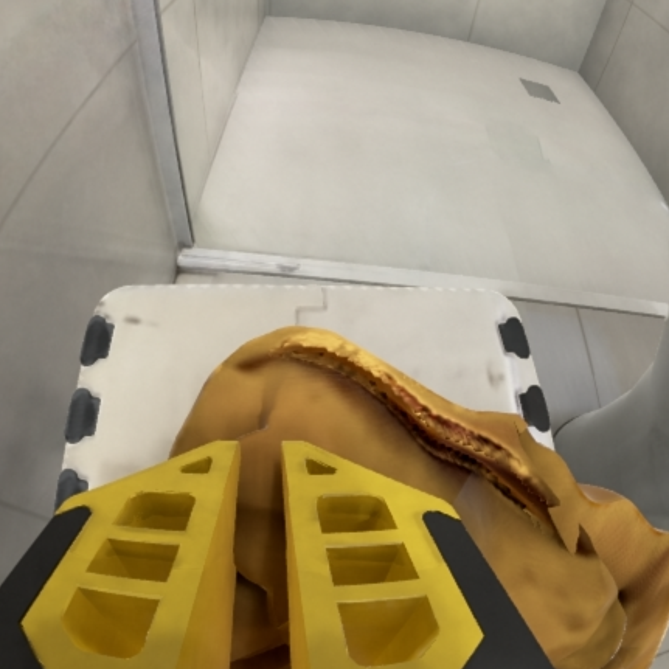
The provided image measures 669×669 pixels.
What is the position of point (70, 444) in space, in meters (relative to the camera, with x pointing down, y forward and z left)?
(0.047, 0.160, 0.107)

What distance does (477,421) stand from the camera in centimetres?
12.6

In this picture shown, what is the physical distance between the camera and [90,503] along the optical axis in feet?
0.198

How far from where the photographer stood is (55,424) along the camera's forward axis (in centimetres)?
29.1

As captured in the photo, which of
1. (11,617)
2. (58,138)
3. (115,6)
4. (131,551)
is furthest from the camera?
(115,6)

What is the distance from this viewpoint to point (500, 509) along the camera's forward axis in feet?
0.412

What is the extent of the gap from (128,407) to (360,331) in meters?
0.107

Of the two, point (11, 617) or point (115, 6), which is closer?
point (11, 617)

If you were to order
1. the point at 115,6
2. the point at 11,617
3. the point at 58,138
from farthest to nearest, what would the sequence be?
the point at 115,6 → the point at 58,138 → the point at 11,617

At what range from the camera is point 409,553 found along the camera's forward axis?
5.6 cm

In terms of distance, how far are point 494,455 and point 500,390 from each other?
3.36 inches

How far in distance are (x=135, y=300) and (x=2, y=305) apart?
100 millimetres

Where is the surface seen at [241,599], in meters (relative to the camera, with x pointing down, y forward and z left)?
(0.055, 0.081, 0.018)

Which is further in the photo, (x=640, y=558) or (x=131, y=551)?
(x=640, y=558)

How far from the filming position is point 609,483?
39.1cm

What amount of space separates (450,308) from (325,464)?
0.155m

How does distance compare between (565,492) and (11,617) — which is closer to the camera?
(11,617)

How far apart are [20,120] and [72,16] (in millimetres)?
95

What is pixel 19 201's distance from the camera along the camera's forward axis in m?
0.215

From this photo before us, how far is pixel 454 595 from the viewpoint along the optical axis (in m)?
0.048

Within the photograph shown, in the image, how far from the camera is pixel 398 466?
10.7 cm

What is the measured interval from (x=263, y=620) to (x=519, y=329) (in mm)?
183

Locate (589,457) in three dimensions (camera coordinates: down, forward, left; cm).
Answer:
(13.7, 43.8, -28.4)
